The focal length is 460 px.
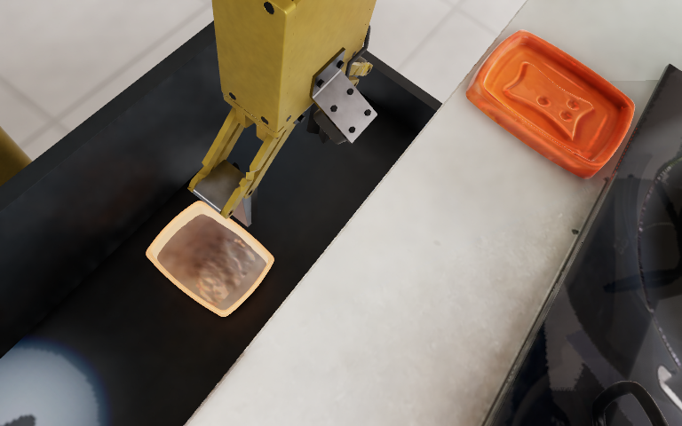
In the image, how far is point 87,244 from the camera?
1.362 feet

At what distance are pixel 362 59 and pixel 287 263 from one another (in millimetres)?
233

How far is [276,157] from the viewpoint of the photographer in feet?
1.75

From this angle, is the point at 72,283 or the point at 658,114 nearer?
the point at 658,114

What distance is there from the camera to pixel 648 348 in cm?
26.6

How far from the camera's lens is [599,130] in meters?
0.33

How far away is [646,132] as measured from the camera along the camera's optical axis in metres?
0.33

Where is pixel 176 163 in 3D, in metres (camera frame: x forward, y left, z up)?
(0.460, 0.165, 0.049)

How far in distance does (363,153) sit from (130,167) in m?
0.27

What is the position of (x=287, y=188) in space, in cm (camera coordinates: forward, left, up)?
(52.2, 6.1, 2.8)

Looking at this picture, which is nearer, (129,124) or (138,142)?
(129,124)

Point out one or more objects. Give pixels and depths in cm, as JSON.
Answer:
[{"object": "pan grate", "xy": [657, 421], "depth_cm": 19.1}, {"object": "orange plastic lid", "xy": [582, 117], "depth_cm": 32.7}, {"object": "orange plastic tub", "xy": [207, 241], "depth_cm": 46.8}]

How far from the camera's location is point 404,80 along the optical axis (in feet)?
1.77

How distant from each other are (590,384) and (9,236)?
1.259ft

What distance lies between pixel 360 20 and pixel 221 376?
0.34 m

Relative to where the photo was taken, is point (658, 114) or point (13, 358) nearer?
point (658, 114)

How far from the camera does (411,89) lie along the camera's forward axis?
1.764 ft

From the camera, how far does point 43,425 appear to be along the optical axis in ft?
1.31
